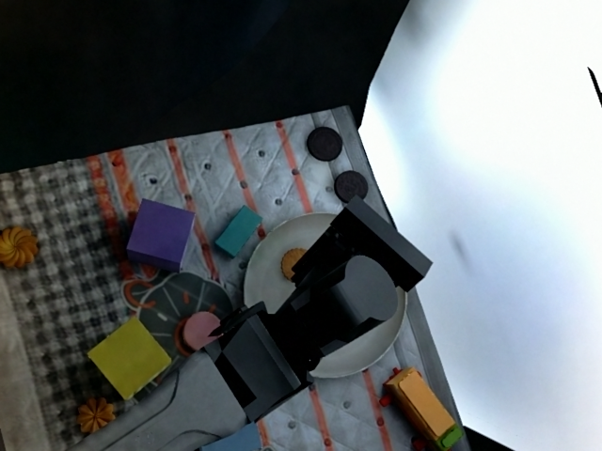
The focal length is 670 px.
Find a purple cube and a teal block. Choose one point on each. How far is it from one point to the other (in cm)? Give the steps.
Purple cube: at (148, 241), depth ≈ 71.7 cm
Teal block: at (238, 238), depth ≈ 78.2 cm
Difference across the image ≈ 9.1 cm
Depth difference = 78.2 - 71.7 = 6.5 cm
Distance = √(difference across the image² + depth difference²) = √(9.1² + 6.5²) = 11.2 cm
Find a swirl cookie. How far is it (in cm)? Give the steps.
Position in the image: (13, 250)
Edge pixels: (19, 226), (19, 267)
Size in pixels = 267 - 226 = 41 px
Physical size ≈ 4.7 cm
Depth = focal length · physical size / size in pixels = 670 · 4.7 / 41 = 76.8 cm
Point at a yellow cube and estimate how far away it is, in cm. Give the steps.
Position in the image: (117, 356)
Edge pixels: (110, 334), (149, 381)
Size in pixels = √((149 - 110)² + (381 - 334)²) = 61 px
Physical size ≈ 6.3 cm
Depth = focal length · physical size / size in pixels = 670 · 6.3 / 61 = 69.2 cm
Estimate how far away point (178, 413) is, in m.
0.465
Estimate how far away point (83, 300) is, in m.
0.747
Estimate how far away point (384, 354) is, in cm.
77.4
